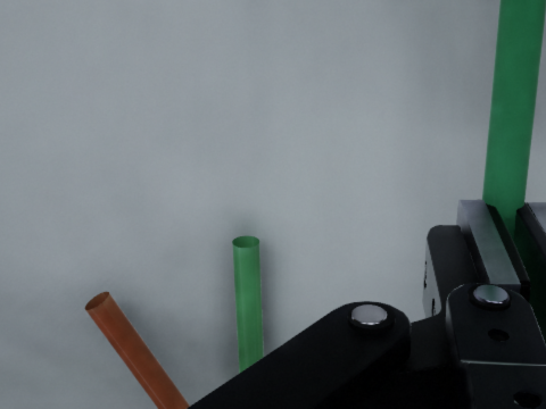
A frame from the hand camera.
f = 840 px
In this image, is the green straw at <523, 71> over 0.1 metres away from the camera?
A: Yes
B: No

A

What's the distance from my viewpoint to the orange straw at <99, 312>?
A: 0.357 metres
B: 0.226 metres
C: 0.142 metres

B

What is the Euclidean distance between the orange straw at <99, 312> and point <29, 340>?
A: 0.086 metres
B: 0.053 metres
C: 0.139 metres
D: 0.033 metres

B

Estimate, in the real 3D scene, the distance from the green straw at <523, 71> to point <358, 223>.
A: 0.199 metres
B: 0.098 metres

B

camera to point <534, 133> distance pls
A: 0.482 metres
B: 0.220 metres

B

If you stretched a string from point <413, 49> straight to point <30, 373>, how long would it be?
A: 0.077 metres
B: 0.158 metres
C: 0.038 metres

B

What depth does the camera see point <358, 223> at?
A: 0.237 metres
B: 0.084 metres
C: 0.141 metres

A

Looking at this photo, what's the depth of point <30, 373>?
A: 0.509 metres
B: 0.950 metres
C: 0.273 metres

C

